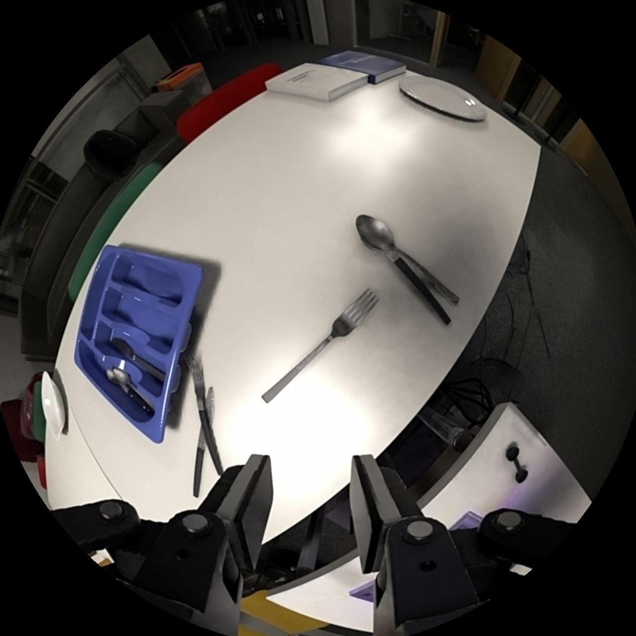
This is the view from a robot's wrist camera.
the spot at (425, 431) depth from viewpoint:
0.64 m
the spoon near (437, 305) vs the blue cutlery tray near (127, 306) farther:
the blue cutlery tray
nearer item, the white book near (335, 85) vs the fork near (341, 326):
the fork
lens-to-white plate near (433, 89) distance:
0.36 m
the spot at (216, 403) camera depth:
0.29 m
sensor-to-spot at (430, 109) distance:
0.35 m
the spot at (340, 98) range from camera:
0.38 m
